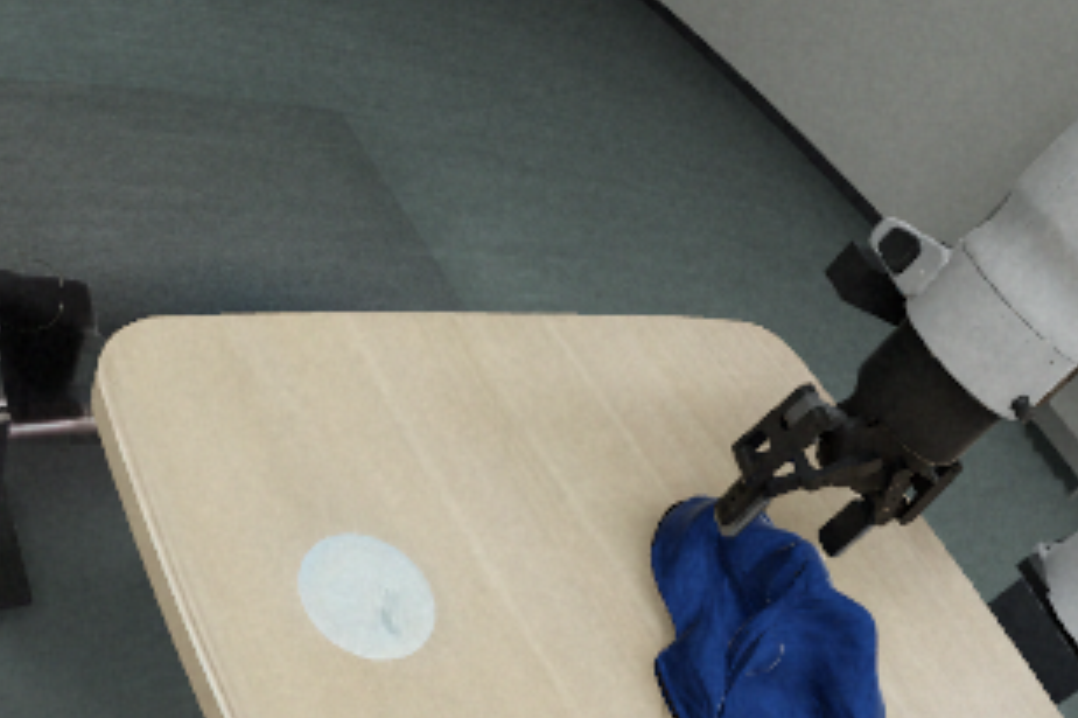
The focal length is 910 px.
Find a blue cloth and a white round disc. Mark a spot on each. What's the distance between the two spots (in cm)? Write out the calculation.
Blue cloth: at (806, 656), depth ≈ 50.9 cm
White round disc: at (344, 586), depth ≈ 43.4 cm
Offset across the image ≈ 25.1 cm
Depth offset = 50.9 − 43.4 = 7.5 cm
Distance = √(offset across the image² + depth offset²) = √(25.1² + 7.5²) = 26.2 cm
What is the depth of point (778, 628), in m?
0.501
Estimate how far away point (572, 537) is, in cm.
55.1
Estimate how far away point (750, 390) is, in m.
0.809
